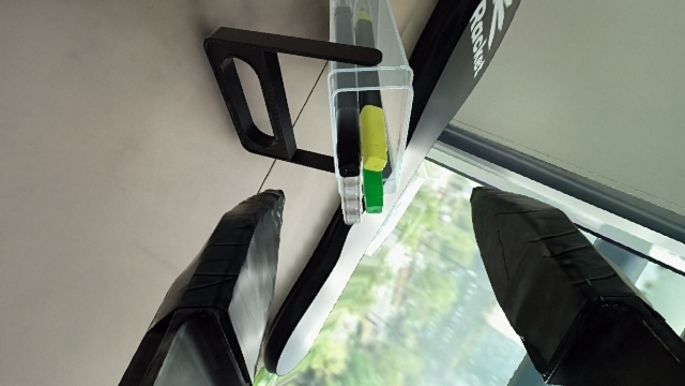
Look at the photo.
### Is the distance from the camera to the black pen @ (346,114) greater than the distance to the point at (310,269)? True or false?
false

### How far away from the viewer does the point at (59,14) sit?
12.2 cm from the camera.

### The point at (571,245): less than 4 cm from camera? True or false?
false

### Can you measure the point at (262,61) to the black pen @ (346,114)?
About 5.7 cm apart.

